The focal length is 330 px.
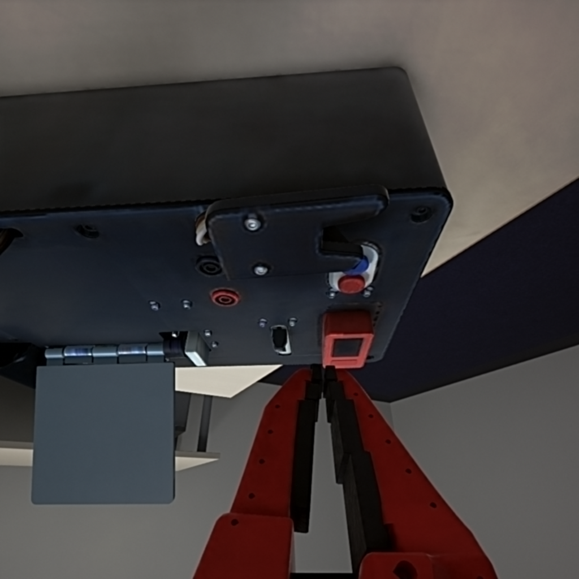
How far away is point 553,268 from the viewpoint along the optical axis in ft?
4.970

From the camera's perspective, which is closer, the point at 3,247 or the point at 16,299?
the point at 3,247

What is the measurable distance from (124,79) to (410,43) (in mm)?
127

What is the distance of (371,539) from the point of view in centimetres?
8.0

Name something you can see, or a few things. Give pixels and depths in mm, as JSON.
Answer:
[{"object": "black task board box", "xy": [95, 224], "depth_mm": 116}]

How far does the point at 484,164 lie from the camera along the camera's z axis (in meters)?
0.189

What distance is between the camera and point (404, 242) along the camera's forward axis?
124mm

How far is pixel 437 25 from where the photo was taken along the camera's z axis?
0.134 metres

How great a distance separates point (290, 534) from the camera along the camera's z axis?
0.072 meters

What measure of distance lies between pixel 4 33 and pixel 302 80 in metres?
0.124

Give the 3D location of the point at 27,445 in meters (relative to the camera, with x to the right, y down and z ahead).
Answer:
(-0.960, 0.574, 1.212)

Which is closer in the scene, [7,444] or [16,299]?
[16,299]

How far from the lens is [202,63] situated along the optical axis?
5.71 inches

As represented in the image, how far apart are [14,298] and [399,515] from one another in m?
0.183

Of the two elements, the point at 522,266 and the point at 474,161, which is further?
the point at 522,266

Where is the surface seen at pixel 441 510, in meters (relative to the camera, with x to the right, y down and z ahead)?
(0.039, 0.057, 0.085)

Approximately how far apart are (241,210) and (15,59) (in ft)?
0.486

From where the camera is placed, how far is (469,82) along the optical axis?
0.152 metres
